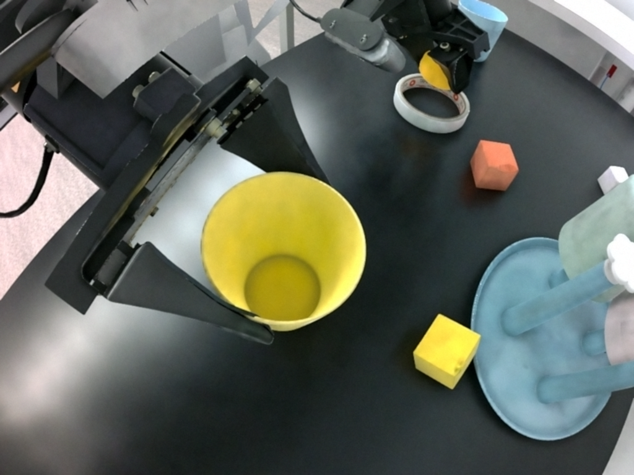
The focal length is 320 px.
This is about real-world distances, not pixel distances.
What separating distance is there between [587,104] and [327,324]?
1.822ft

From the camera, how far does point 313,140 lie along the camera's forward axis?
319mm

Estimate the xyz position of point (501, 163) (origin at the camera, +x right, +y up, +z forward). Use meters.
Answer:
(0.174, 0.070, 0.266)

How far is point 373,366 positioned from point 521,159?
0.282 metres

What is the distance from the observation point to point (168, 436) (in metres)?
0.195

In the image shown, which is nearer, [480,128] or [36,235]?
[480,128]

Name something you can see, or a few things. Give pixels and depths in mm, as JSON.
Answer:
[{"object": "yellow block", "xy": [451, 360], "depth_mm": 184}, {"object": "orange block", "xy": [499, 159], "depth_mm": 268}, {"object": "yellow cup", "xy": [283, 245], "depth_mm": 216}, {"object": "white tape roll", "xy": [461, 99], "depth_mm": 334}]

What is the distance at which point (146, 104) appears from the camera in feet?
0.288

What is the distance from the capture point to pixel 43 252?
264 millimetres

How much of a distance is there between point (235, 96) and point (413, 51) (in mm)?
235

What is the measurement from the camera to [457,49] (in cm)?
22.2

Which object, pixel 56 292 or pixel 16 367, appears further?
pixel 16 367

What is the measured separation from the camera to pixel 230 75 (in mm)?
138

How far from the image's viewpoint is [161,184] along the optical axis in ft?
0.399

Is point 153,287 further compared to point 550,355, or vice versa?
point 550,355

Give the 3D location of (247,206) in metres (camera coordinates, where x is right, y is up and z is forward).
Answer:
(-0.037, 0.017, 0.171)

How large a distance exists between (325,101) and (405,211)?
16.3cm

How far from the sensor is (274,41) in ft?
4.988
